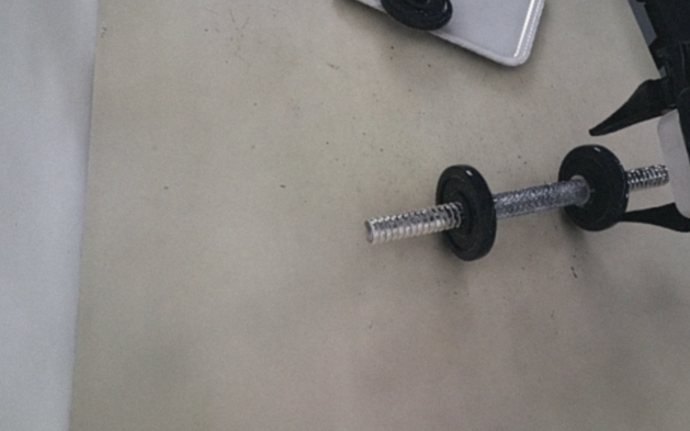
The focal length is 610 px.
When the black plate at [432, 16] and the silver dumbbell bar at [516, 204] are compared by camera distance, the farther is the black plate.
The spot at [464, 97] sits 28.5 in from the camera.
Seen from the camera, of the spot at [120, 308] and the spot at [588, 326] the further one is the spot at [588, 326].
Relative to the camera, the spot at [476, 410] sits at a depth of 21.5 in.
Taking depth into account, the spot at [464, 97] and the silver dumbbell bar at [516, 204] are 7.3 in apart.
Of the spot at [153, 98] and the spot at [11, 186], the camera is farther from the spot at [153, 98].
